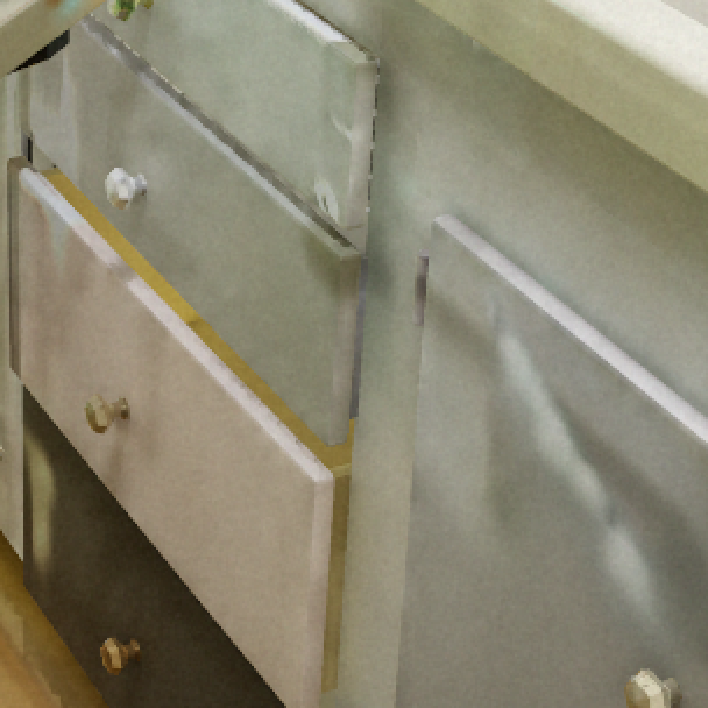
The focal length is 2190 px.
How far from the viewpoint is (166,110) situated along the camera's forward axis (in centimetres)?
148.6

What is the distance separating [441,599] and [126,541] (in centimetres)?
47.1

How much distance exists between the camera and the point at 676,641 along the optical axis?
1108mm

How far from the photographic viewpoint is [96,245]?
1.64 metres

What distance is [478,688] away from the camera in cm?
130.3

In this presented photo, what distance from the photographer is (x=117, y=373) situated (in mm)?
1646

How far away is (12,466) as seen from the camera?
1984 millimetres

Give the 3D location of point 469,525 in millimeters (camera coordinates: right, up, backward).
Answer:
(66, -98, -1269)

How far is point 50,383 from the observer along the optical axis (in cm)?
178.0

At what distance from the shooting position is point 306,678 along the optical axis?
1.48m

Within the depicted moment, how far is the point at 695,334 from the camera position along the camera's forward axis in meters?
1.06

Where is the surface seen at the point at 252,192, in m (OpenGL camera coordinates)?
(-0.065, 0.103, -1.394)

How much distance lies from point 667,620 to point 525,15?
31.2 cm

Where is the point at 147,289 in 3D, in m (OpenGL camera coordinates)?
(-0.150, 0.047, -1.589)
